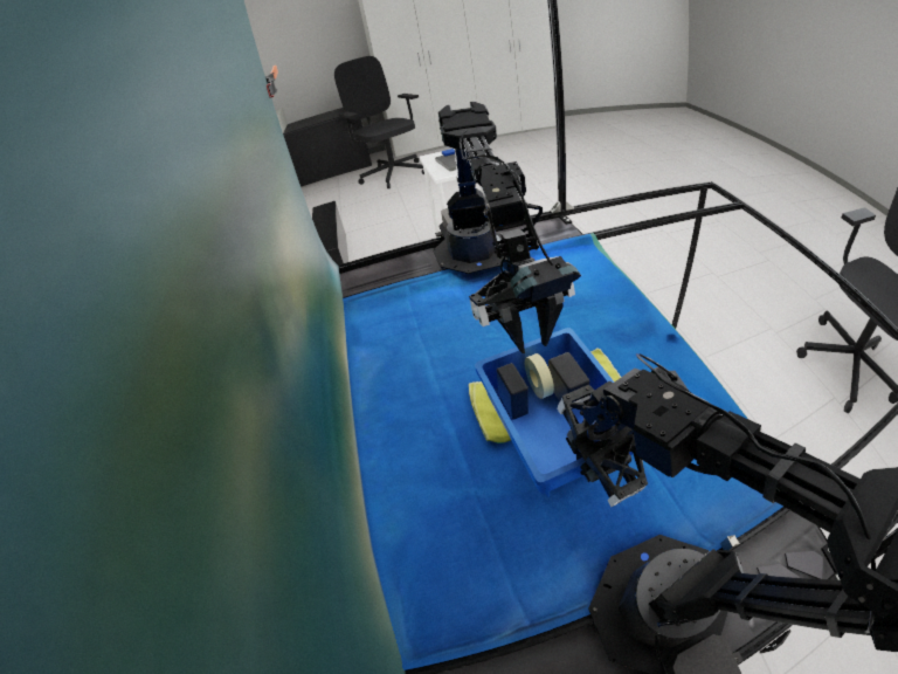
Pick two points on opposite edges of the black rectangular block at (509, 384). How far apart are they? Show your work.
Physical size ≈ 8.8 cm
Edges: (501, 367), (525, 415)
Size in pixels = √((525 - 501)² + (415 - 367)²) = 54 px
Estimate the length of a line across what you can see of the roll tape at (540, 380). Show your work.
Physical size ≈ 6.9 cm
Edges: (531, 355), (546, 396)
Size in pixels = √((546 - 531)² + (396 - 355)²) = 44 px
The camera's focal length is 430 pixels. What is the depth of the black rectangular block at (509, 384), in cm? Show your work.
Distance from the camera = focal length · physical size / size in pixels = 430 · 8.8 / 54 = 70.1 cm
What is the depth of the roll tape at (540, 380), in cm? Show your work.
Distance from the camera = focal length · physical size / size in pixels = 430 · 6.9 / 44 = 67.4 cm
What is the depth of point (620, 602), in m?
0.477
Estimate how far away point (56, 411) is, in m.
0.142
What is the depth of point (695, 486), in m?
0.599
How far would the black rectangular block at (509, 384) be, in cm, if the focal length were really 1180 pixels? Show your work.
Distance from the camera = focal length · physical size / size in pixels = 1180 · 8.8 / 54 = 192.3 cm
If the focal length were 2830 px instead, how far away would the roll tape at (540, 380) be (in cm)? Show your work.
Distance from the camera = focal length · physical size / size in pixels = 2830 · 6.9 / 44 = 443.8 cm
